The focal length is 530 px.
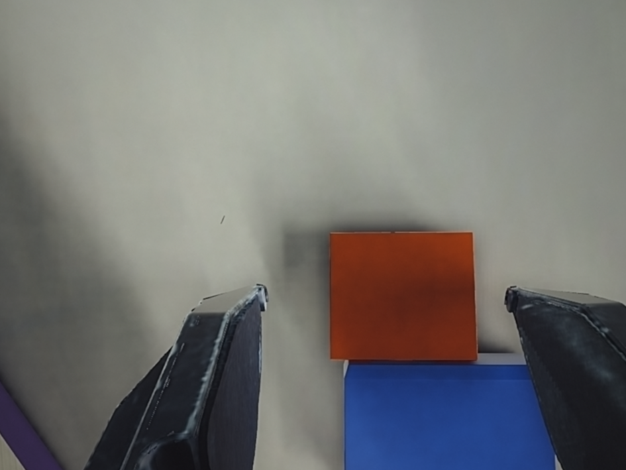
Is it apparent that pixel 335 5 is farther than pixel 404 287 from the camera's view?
Yes

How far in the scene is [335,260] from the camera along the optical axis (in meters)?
0.118

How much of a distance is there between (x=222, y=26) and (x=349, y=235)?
0.067m

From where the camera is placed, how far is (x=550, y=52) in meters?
0.134

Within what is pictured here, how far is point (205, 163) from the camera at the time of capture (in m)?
0.137

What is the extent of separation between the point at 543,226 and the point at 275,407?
0.081 meters

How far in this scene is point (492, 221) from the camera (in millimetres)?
132

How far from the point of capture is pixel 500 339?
130 millimetres

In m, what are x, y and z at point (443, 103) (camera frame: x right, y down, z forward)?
(0.033, -0.034, 0.135)

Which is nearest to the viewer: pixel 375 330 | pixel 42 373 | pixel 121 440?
pixel 121 440

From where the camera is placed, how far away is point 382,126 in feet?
0.443

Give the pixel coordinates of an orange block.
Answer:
[430,295]

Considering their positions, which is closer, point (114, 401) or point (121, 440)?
point (121, 440)

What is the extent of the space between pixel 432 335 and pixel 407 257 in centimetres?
1.8

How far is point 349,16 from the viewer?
0.138 metres

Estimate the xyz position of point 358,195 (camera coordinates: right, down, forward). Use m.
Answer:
(0.012, -0.010, 0.134)

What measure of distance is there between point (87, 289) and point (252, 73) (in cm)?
7.0

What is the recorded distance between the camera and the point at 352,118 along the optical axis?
0.136m
